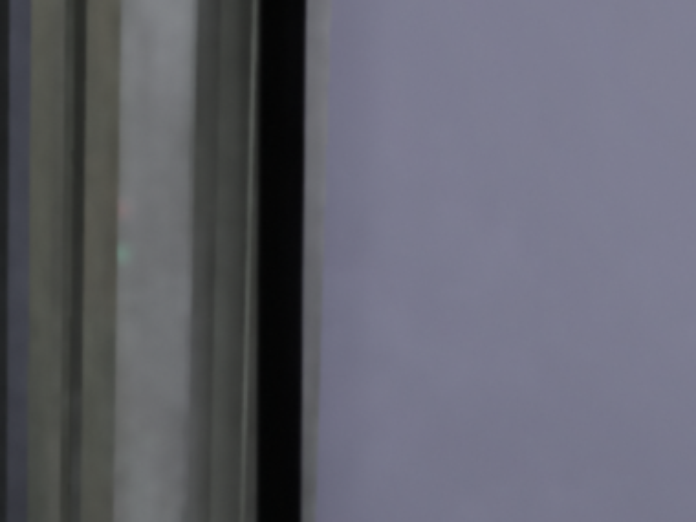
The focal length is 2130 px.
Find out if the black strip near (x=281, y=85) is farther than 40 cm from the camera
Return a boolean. False
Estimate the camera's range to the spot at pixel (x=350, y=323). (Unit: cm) Around 31.7 cm
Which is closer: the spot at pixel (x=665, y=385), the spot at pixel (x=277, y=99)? The spot at pixel (x=277, y=99)
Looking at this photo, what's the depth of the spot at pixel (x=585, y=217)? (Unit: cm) Around 33.7 cm
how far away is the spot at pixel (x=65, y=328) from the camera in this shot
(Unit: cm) Around 28.1 cm
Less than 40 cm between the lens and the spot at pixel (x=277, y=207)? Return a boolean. True
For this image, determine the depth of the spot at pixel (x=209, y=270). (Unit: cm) Around 27.9 cm
